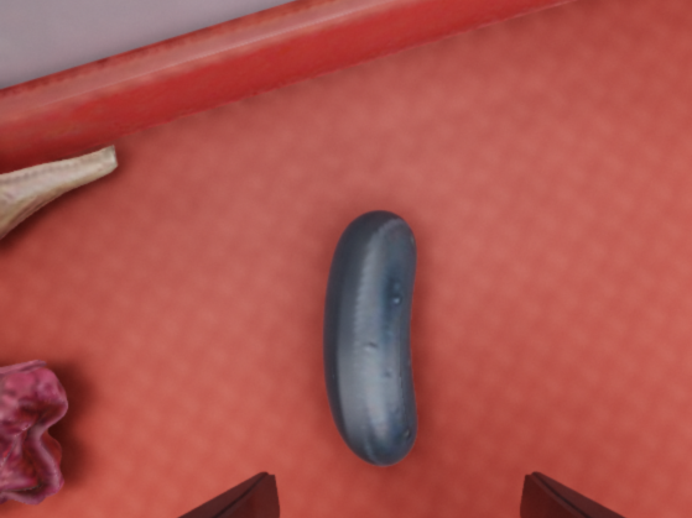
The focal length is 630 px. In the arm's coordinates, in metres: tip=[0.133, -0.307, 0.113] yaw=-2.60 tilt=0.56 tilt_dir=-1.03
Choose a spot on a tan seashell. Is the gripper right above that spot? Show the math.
Tan seashell: pixel (62, 174)
Where the gripper would land: (399, 419)
Offset right in the image ≈ -0.094 m
Offset up in the image ≈ 0.066 m
Image right, in the arm's axes = (cos(yaw), sin(yaw)) = (cos(-2.60), sin(-2.60)) = (-0.857, -0.516)
Image up, in the arm's axes = (-sin(yaw), cos(yaw)) = (0.516, -0.857)
Move = offset right × image right + offset up × image up = -0.094 × (-0.857, -0.516) + 0.066 × (0.516, -0.857) = (0.115, -0.008) m
New position = tip + move = (0.133, -0.307) + (0.115, -0.008) = (0.248, -0.315) m
Length of the move = √(0.115² + (-0.008)²) = 0.115 m
Lined up (within 0.02 m)? 0.115 ≥ 0.02, so no
